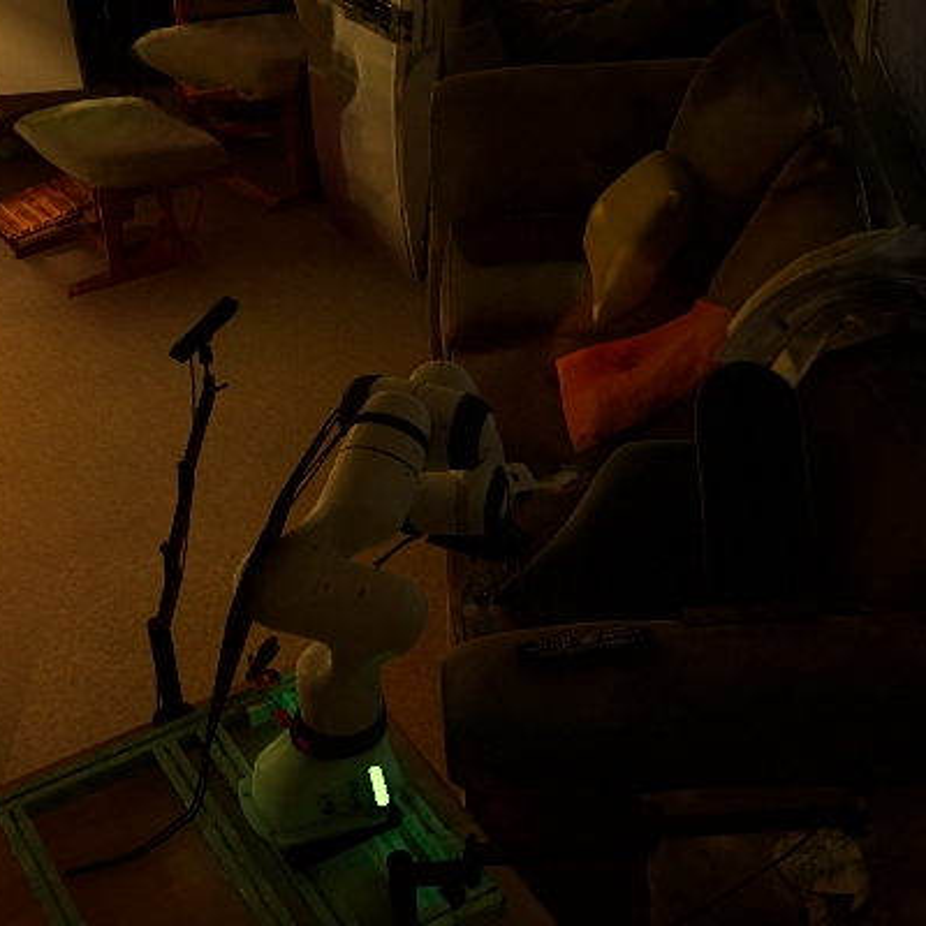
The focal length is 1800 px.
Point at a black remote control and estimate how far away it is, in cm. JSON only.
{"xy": [642, 642], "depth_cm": 267.2}
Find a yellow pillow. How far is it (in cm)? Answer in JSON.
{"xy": [647, 228], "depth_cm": 364.0}
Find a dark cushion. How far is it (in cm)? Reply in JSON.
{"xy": [746, 450], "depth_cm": 281.6}
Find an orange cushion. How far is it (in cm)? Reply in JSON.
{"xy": [616, 397], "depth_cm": 344.5}
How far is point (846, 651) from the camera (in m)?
2.651
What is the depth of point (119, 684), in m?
3.863
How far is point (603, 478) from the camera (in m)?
3.146
